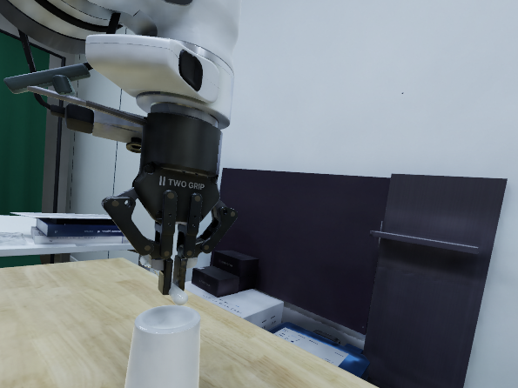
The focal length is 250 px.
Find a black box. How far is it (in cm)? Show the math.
Location: (203, 278)
Edge pixels: (192, 272), (238, 291)
Span in pixels = sqrt((238 - 192)**2 + (291 - 272)**2) = 50 px
Actual span ~ 23.0 cm
Distance = focal length * actual span / span in pixels = 250 * 23.0 / 50 = 115.0 cm
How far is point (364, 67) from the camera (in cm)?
96.1
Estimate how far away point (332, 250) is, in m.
1.008
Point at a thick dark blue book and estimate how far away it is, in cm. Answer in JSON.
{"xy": [84, 230], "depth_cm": 91.4}
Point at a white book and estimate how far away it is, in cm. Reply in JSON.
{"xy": [63, 240], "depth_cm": 88.3}
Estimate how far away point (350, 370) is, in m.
0.793
